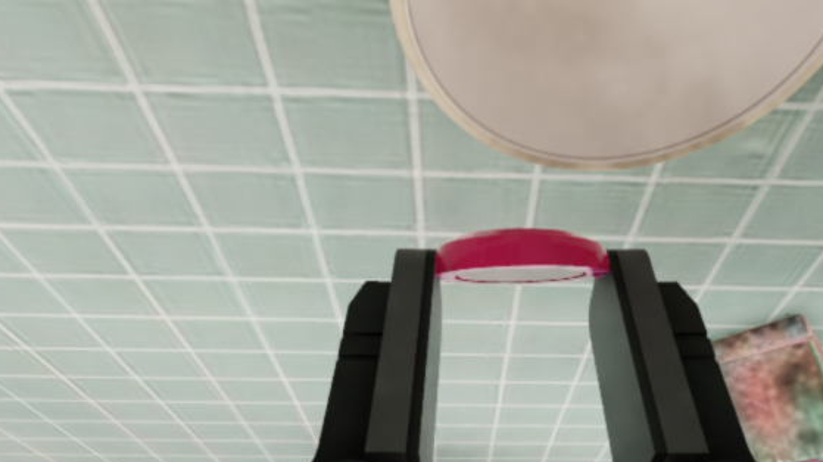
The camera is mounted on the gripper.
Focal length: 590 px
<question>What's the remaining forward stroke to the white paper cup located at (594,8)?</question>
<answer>0.078 m</answer>
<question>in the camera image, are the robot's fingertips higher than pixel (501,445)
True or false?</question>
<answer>true</answer>
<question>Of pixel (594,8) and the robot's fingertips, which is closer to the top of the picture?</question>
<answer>pixel (594,8)</answer>
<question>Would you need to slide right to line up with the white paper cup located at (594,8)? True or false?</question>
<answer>true</answer>
